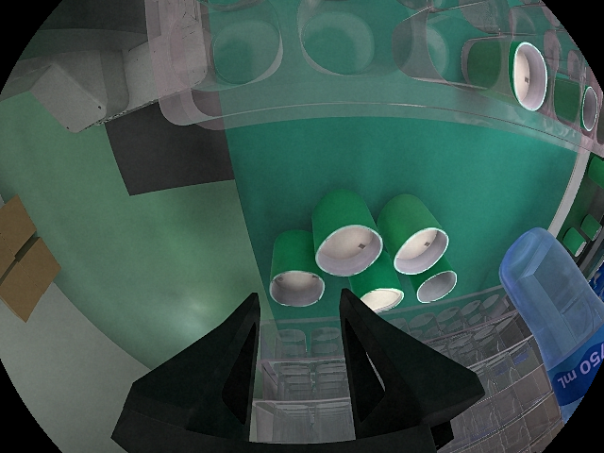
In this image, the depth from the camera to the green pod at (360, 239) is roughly 107mm.
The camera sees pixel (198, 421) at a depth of 34mm.
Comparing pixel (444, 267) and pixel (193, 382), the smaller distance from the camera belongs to pixel (193, 382).
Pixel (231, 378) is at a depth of 80mm.
